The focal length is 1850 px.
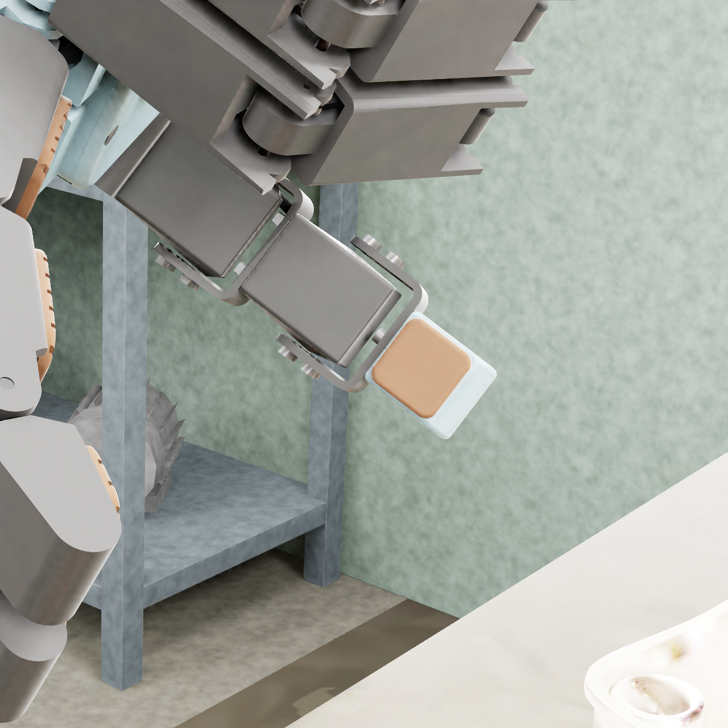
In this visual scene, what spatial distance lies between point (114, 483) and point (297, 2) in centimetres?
175.8

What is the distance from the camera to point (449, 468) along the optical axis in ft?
7.514

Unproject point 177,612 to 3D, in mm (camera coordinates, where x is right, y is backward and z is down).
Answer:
(-233, -2316, 311)

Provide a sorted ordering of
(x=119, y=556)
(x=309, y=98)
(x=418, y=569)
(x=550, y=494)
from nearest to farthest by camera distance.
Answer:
(x=309, y=98)
(x=119, y=556)
(x=550, y=494)
(x=418, y=569)

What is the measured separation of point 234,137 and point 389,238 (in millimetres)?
1931

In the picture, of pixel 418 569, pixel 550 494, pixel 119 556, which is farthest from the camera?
pixel 418 569

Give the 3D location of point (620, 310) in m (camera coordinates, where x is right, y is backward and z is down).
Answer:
(0.289, -2.086, -0.061)

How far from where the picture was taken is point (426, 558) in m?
2.346

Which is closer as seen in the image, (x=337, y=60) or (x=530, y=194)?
(x=337, y=60)

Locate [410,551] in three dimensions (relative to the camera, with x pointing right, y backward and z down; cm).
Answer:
(6.0, -236.0, 23.9)

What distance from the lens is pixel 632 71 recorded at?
6.583ft

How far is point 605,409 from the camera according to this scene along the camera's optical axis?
2.129 meters

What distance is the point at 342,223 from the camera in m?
2.245

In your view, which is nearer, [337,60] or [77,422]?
[337,60]

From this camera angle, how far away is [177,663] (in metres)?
2.190

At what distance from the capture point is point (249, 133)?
331mm

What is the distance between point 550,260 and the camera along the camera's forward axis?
6.981 ft

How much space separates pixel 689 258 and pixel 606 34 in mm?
260

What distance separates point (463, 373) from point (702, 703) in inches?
3.69

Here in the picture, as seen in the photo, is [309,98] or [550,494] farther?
[550,494]

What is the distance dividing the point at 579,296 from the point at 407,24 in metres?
1.813

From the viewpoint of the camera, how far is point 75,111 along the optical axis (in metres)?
0.374

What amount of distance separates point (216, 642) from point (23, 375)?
1992 millimetres
